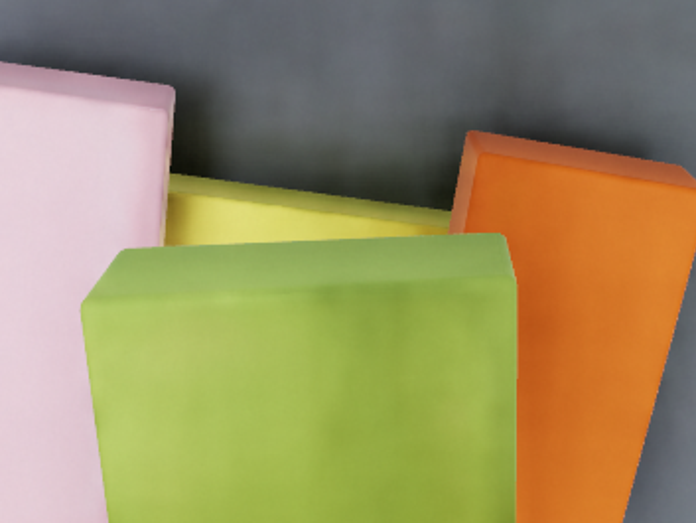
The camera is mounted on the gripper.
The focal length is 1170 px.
Point x=56, y=178 is at a depth of 6 in.
Out of point x=643, y=348 and point x=332, y=350, closest to the camera is point x=332, y=350.
Measured from the camera, point x=142, y=137 is 6 in away.
The distance from the camera to point x=269, y=131 is 7 in.
The range from the camera to point x=533, y=107 is 7 in.
Point x=531, y=433 lies at roughly 6 in from the camera.
